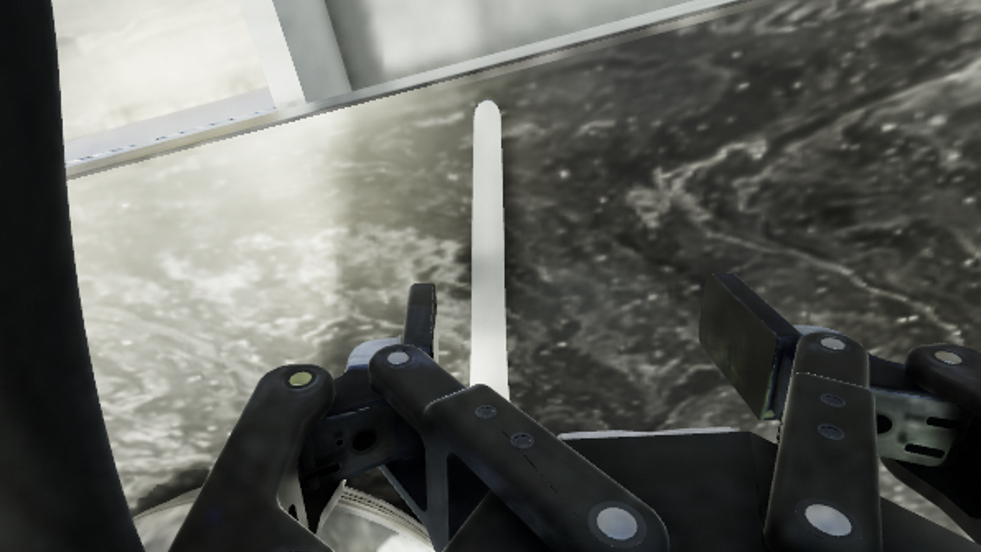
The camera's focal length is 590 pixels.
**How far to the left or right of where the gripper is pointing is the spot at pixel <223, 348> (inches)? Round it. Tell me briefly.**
About 4 inches to the left, I think.

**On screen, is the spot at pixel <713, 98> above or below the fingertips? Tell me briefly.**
In the picture, the spot at pixel <713, 98> is above the fingertips.

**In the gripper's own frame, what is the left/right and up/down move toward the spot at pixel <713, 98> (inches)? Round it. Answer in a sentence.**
Go 1 inch to the right and 2 inches up.

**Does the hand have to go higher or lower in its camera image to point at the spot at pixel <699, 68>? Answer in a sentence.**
Shift up, then it points at the spot at pixel <699, 68>.

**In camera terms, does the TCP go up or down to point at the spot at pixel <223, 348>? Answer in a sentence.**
Go down to aim at the spot at pixel <223, 348>.

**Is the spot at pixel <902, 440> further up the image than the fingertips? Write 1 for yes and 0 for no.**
0.

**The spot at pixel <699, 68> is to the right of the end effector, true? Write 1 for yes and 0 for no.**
1

